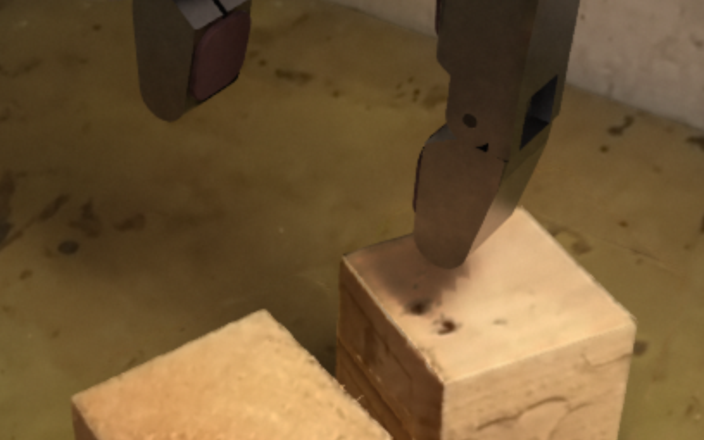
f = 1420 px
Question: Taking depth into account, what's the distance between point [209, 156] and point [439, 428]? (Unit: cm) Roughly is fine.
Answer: 26 centimetres

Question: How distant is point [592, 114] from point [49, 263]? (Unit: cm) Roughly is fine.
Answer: 29 centimetres

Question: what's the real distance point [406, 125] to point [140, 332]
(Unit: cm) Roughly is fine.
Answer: 19 centimetres

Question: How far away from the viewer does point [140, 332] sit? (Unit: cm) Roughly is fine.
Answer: 60 centimetres

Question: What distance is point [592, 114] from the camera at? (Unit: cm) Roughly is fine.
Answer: 73 centimetres

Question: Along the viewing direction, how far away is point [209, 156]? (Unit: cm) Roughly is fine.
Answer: 70 centimetres

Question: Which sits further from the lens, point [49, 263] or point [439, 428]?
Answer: point [49, 263]

